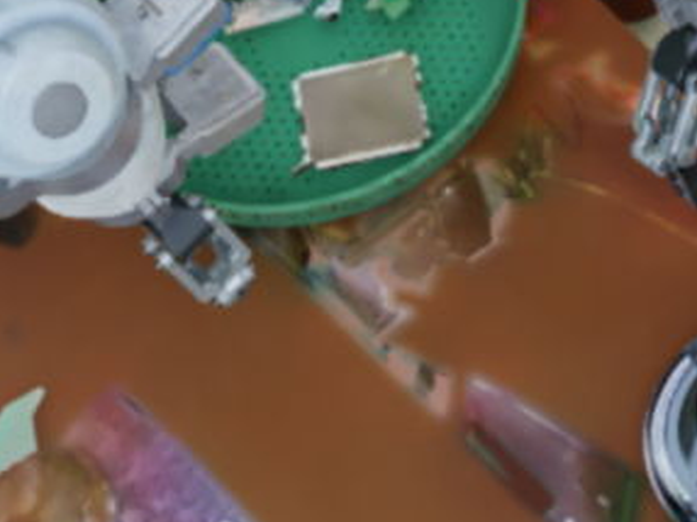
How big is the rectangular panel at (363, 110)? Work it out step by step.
Physical size ≈ 7.0 cm
Edges: (302, 123), (421, 98)
Size in pixels = √((421 - 302)² + (123 - 98)²) = 122 px
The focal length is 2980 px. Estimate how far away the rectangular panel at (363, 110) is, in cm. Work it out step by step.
Distance from the camera = focal length · physical size / size in pixels = 2980 · 7.0 / 122 = 171.0 cm
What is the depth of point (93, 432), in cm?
165.9
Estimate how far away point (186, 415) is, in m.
1.653
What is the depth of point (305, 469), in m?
1.624
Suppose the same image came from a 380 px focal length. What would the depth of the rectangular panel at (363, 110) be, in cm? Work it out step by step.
Distance from the camera = focal length · physical size / size in pixels = 380 · 7.0 / 122 = 21.8 cm
